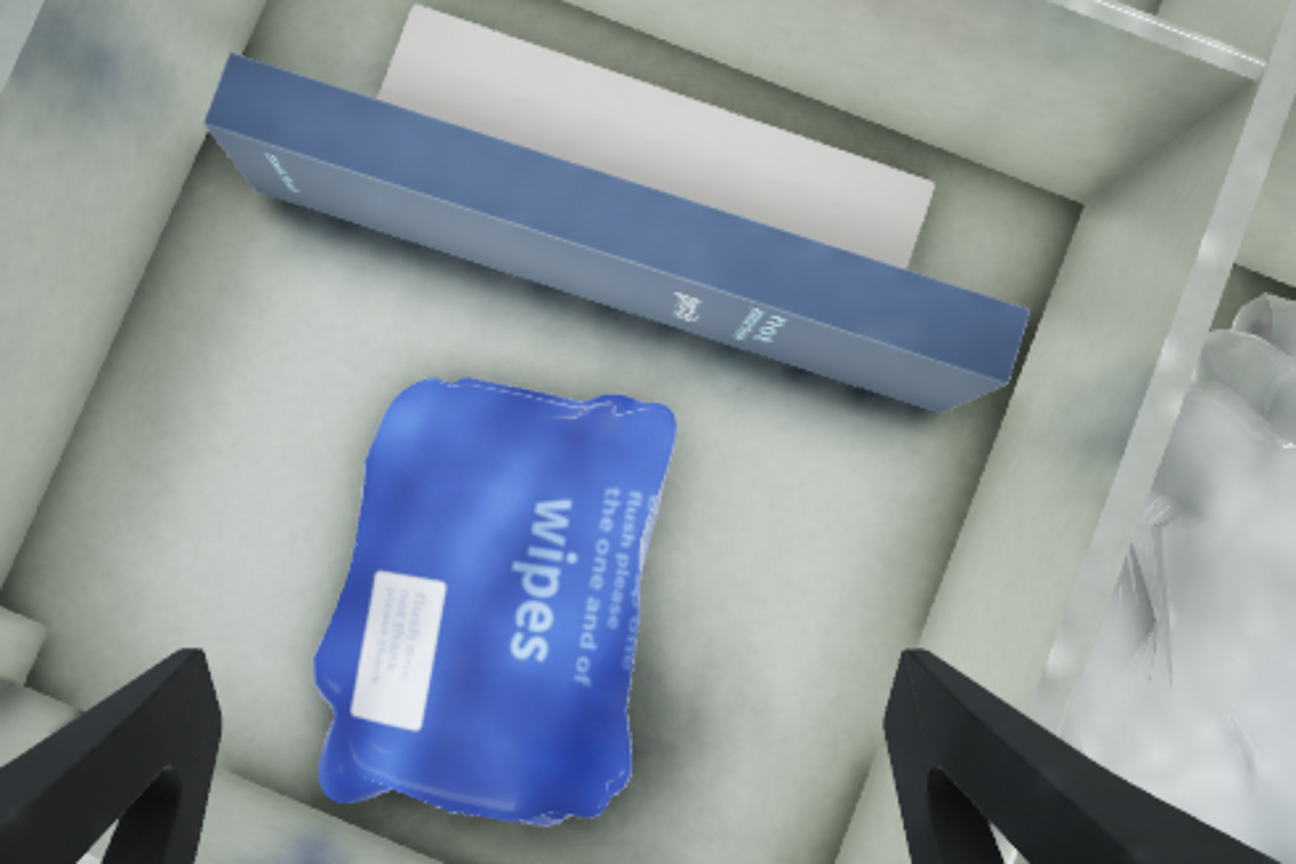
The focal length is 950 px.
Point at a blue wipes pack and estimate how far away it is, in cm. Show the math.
Position in the image: (435, 707)
Endpoints: (459, 813), (516, 387)
Span in the image = √((516 - 459)² + (813 - 387)²) = 430 px
Physical span ≈ 9.9 cm
Distance from the camera = focal length · physical span / span in the image = 950 · 9.9 / 430 = 21.9 cm
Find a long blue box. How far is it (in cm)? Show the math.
Position in the image: (746, 301)
Endpoints: (208, 110), (1011, 369)
Span in the image = √((1011 - 208)² + (369 - 110)²) = 844 px
Physical span ≈ 18.3 cm
Distance from the camera = focal length · physical span / span in the image = 950 · 18.3 / 844 = 20.6 cm
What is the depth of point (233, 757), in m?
0.23
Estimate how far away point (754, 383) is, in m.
0.24
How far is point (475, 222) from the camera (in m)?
0.21
